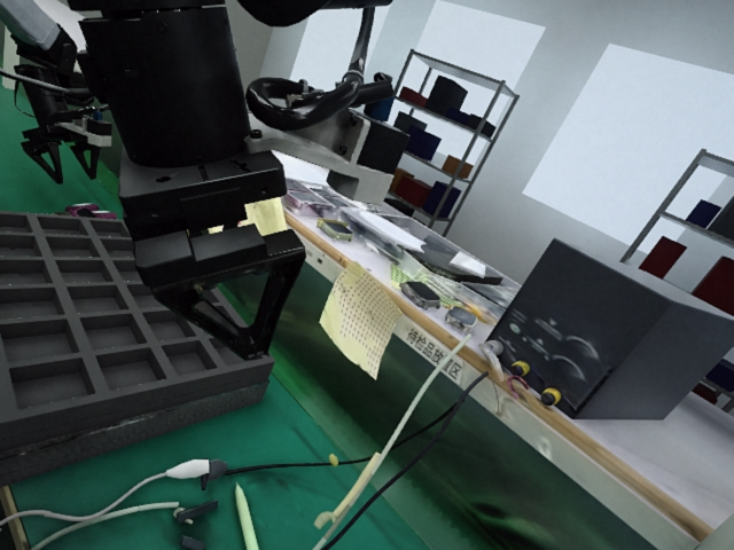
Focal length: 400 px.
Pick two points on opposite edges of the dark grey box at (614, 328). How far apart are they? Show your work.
True span ~ 17.4 cm
Edges: (570, 418), (643, 271)
Apparent span = sqrt((643 - 570)**2 + (418 - 271)**2) = 164 px
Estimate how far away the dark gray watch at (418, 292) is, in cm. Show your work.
True span ~ 4.8 cm
Edges: (406, 281), (434, 306)
Apparent span = sqrt((434 - 406)**2 + (306 - 281)**2) = 38 px
Distance = focal length * true span / apparent span = 400 * 4.8 / 38 = 50.5 cm
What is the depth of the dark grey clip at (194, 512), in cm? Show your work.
True span ~ 4.5 cm
Edges: (175, 518), (217, 507)
Apparent span = sqrt((217 - 175)**2 + (518 - 507)**2) = 43 px
Distance = focal length * true span / apparent span = 400 * 4.5 / 43 = 41.9 cm
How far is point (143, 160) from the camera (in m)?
0.171
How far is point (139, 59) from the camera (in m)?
0.146
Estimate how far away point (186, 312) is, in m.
0.172
